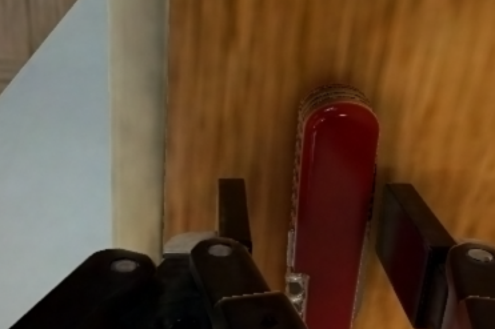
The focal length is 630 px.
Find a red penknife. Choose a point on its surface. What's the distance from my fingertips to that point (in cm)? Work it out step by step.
Where the fingertips would meet: at (311, 211), depth ≈ 17.2 cm
Red penknife: at (324, 277), depth ≈ 17.4 cm
Forward = object depth - fingertip depth = 17.4 - 17.2 = 0.2 cm
Right of the fingertips ≈ 0.4 cm
Down from the fingertips ≈ 1.8 cm
Straight-line distance = sqrt(forward^2 + right^2 + down^2) = sqrt(0.2^2 + 0.4^2 + 1.8^2) = 1.9 cm
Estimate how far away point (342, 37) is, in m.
0.16
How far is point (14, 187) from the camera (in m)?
0.30
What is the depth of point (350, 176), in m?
0.16
